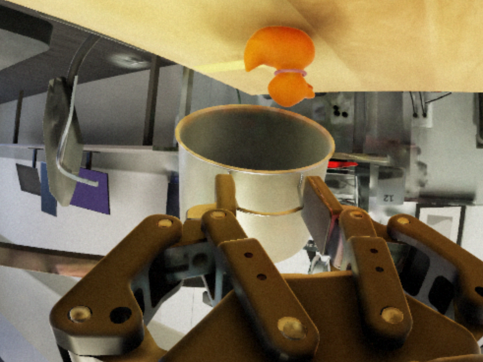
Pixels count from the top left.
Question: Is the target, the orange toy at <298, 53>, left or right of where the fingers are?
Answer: Should be right.

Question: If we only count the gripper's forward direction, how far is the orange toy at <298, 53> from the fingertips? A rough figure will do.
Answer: Roughly 3 in ahead of the tips.

